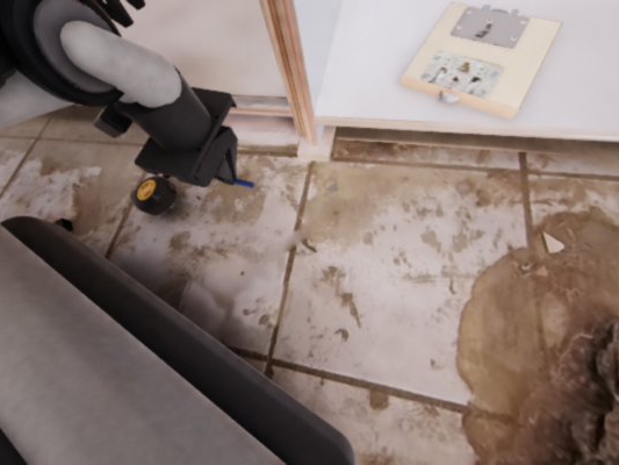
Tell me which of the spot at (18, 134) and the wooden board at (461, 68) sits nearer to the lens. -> The wooden board at (461, 68)
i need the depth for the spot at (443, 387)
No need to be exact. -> 10 in
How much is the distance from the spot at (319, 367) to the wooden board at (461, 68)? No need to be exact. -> 16 in
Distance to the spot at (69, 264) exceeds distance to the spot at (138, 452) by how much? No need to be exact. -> 6 in
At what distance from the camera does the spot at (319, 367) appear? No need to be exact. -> 11 in
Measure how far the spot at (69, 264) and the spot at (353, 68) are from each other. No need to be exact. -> 17 in
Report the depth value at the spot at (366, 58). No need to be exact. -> 13 in
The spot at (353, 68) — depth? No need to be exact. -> 13 in
